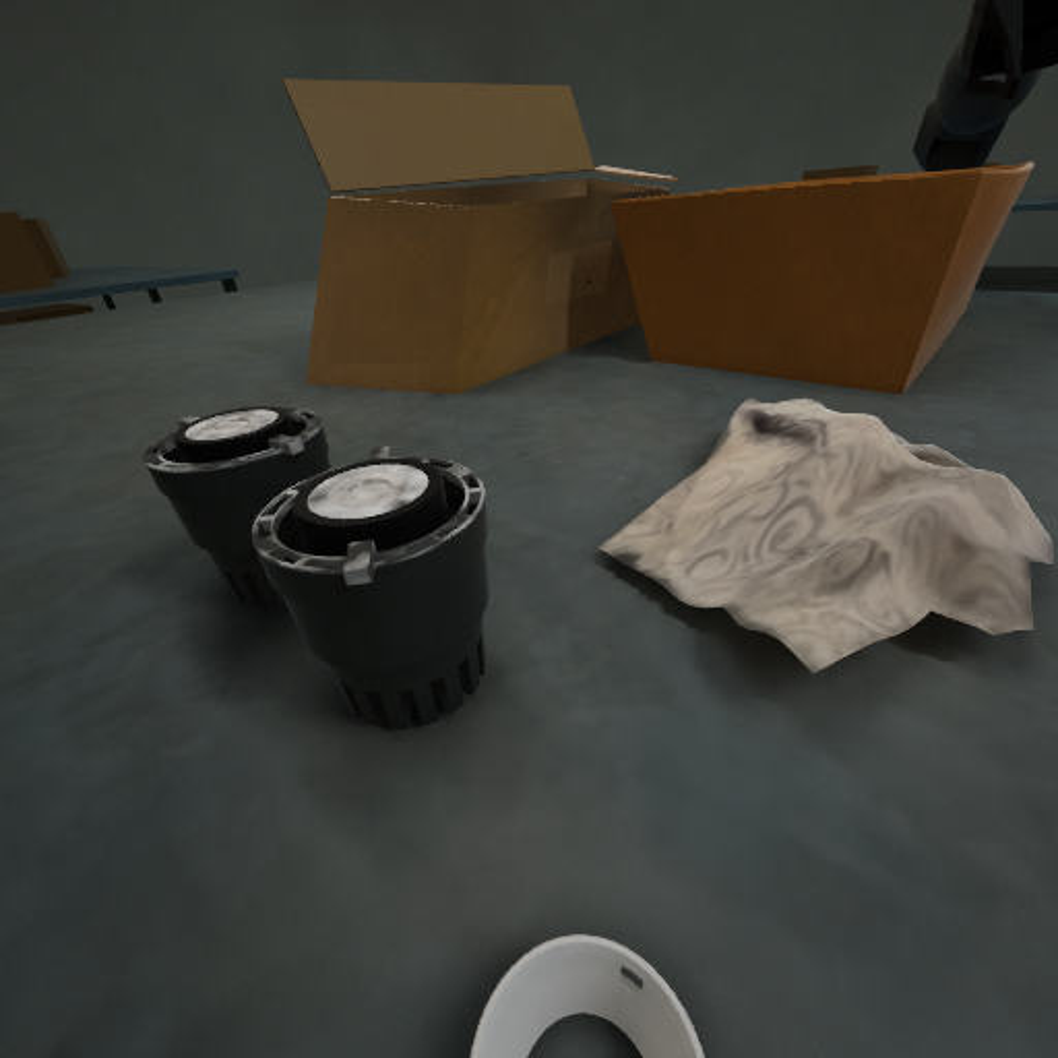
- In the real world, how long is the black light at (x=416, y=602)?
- 83 millimeters.
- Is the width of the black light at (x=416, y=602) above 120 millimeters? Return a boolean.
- False
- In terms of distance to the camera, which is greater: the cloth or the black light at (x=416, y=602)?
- The cloth.
